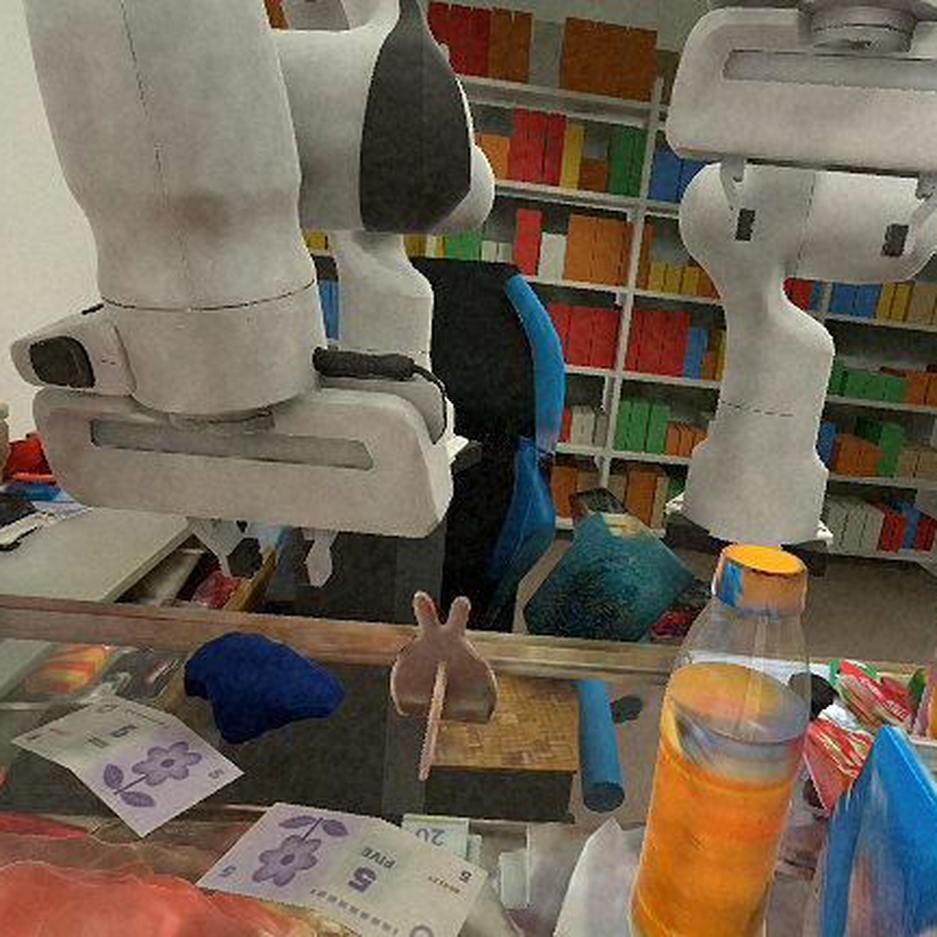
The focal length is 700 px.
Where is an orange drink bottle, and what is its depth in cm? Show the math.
Location: (729, 829)
Edge pixels: (657, 762), (793, 786)
Span in the image = √((793 - 657)² + (786 - 762)²) = 138 px
Physical span ≈ 5.9 cm
Depth = focal length × physical span / span in the image = 700 × 5.9 / 138 = 29.9 cm
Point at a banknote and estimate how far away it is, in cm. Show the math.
Location: (343, 888)
Edge pixels: (240, 837), (470, 907)
Span in the image = √((470 - 240)² + (907 - 837)²) = 240 px
Physical span ≈ 13.1 cm
Depth = focal length × physical span / span in the image = 700 × 13.1 / 240 = 38.2 cm
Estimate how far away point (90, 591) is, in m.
0.964
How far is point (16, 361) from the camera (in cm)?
31.3
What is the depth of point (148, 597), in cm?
127.7
